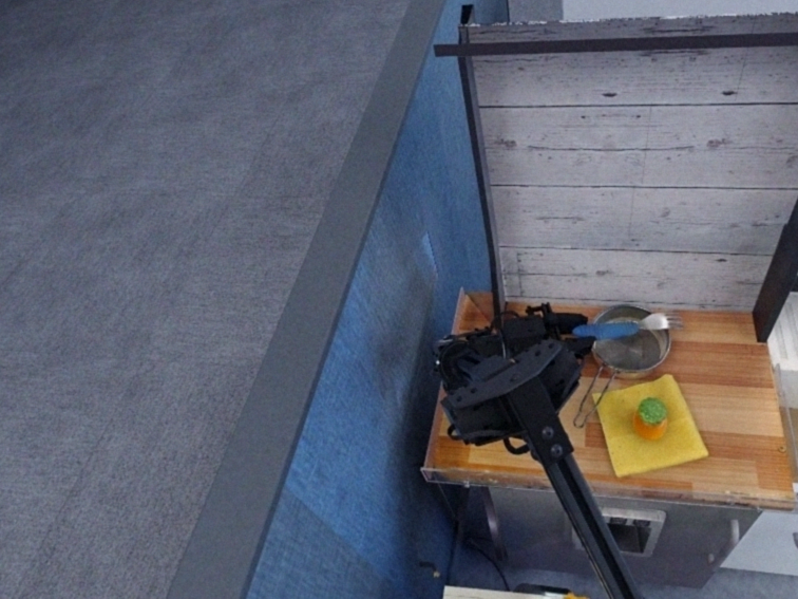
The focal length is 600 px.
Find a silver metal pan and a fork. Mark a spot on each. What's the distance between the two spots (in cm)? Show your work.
Silver metal pan: pixel (632, 350), depth ≈ 77.6 cm
Fork: pixel (594, 329), depth ≈ 73.5 cm
Gap in the image plane ≈ 6.5 cm
Depth gap = 77.6 − 73.5 = 4.1 cm
Total distance = √(gap in the image plane² + depth gap²) = √(6.5² + 4.1²) = 7.7 cm
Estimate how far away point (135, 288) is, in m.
1.721
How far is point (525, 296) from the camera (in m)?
0.833
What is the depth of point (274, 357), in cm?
54.7
